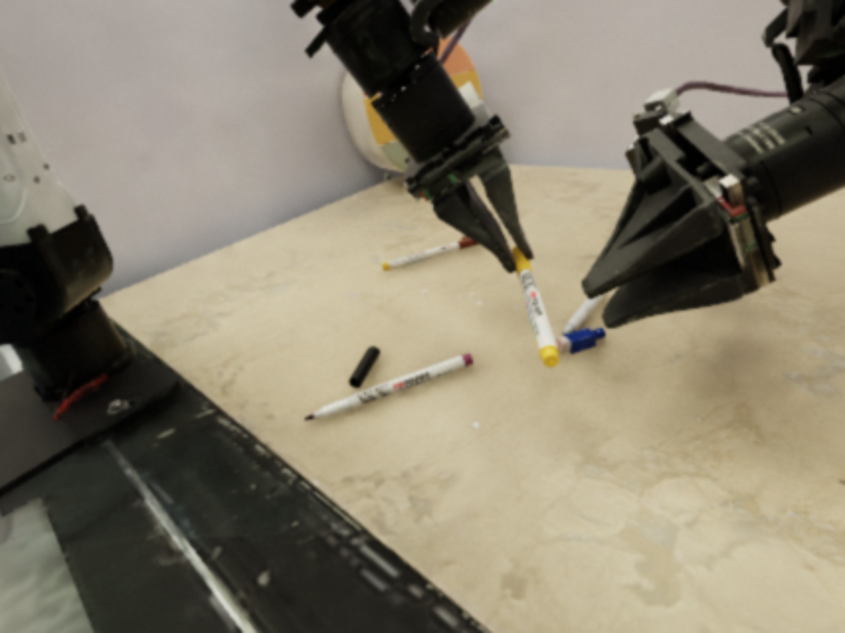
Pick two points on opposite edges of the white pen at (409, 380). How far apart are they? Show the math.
Real span ≈ 13.5 cm
Endpoints: (305, 418), (472, 358)
Span in pixels = √((472 − 305)² + (418 − 358)²) = 177 px
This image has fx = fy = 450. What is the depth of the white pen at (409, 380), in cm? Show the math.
Depth = focal length × real span ÷ span in pixels = 450 × 13.5 ÷ 177 = 34.3 cm
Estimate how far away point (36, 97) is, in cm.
56.1
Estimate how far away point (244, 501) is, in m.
0.281
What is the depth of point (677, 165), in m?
0.262
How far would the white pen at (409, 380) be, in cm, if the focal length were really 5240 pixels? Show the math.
Depth = focal length × real span ÷ span in pixels = 5240 × 13.5 ÷ 177 = 399.7 cm
